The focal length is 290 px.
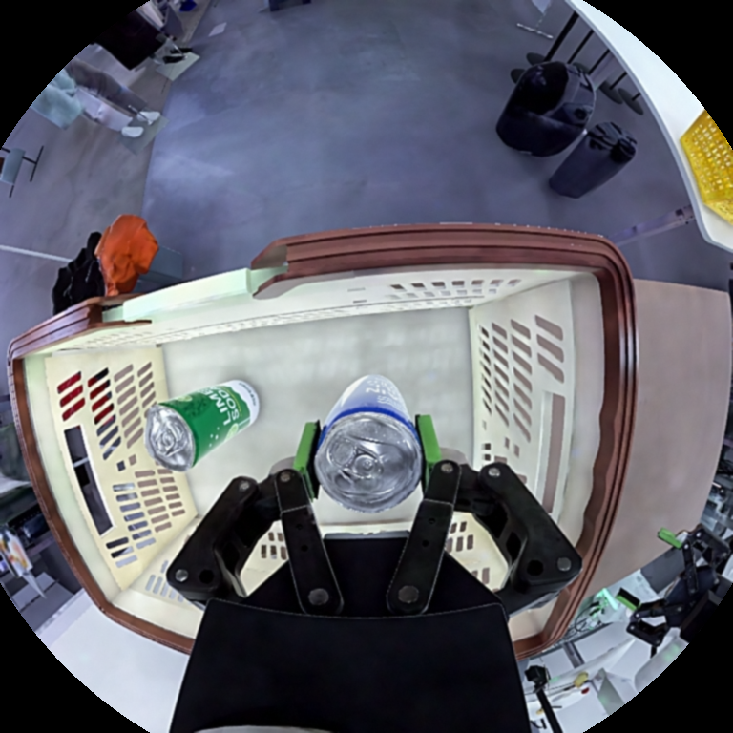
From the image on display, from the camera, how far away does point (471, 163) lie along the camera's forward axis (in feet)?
3.609

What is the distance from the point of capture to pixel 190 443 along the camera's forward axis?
0.174m

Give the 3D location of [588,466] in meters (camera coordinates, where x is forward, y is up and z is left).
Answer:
(0.112, -0.050, -0.112)

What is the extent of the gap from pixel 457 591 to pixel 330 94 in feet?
5.985

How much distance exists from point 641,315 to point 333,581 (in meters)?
0.478

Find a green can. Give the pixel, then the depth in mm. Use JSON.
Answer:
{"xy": [182, 436], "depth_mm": 174}

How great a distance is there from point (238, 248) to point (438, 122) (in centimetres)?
116.8

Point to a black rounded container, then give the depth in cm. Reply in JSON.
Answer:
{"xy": [534, 121], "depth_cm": 81.2}

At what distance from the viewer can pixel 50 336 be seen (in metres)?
0.095

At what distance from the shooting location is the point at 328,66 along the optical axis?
1.047 m

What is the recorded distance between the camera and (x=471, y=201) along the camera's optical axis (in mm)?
1121

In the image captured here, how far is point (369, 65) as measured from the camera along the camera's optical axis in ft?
3.418

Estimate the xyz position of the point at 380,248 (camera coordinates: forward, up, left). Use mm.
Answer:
(87, 37, -4)

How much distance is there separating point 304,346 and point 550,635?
1.073ft

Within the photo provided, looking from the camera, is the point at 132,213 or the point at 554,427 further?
the point at 132,213

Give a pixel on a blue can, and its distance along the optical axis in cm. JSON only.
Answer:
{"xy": [356, 471], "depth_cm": 12.4}

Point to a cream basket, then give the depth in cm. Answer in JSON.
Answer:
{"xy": [274, 336], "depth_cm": 29.5}

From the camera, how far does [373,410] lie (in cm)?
12.7

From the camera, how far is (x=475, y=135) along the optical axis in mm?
1080

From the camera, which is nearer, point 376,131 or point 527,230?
point 527,230

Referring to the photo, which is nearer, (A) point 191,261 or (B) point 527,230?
(B) point 527,230
